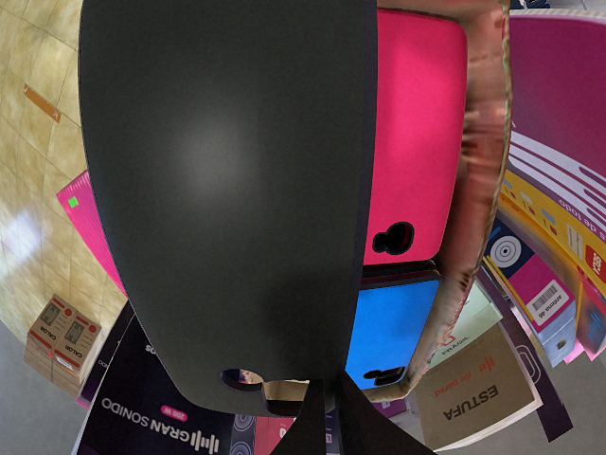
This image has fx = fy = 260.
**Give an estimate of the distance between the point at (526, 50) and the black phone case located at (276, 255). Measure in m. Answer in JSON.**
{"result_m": 0.260}

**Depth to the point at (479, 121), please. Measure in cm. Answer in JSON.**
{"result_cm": 11.3}

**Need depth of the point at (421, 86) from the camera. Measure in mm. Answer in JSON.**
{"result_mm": 111}

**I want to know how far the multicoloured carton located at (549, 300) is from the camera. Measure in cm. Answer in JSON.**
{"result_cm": 38.2}

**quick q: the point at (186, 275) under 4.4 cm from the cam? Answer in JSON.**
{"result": false}

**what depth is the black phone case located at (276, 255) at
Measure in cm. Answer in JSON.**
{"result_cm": 6.1}

